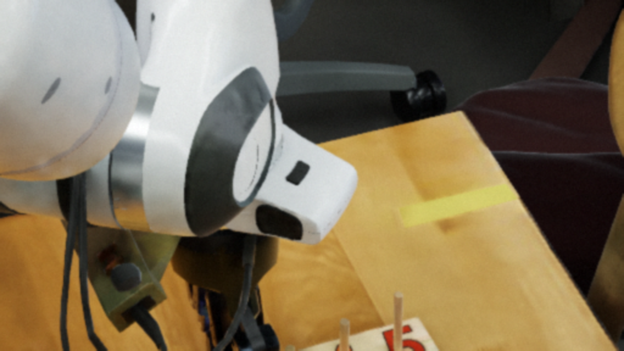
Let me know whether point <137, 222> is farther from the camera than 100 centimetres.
yes
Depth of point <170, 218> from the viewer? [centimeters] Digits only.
130
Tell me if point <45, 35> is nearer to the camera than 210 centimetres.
yes
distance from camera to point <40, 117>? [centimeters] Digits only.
102
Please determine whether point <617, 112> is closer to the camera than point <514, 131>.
yes
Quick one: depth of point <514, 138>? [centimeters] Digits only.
286
